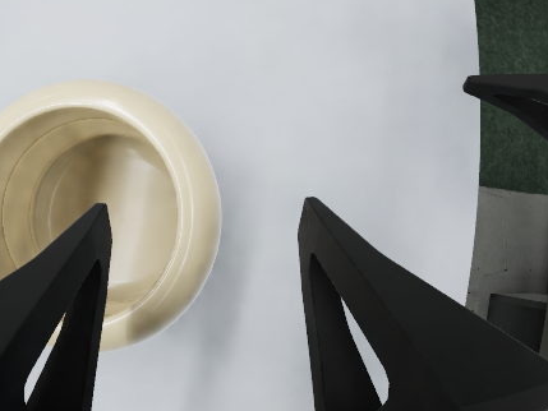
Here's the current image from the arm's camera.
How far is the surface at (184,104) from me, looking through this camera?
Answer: 239 mm
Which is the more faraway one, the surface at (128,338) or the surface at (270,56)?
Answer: the surface at (270,56)
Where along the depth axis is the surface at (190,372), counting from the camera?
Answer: 233 mm
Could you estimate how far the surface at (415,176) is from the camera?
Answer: 258 mm
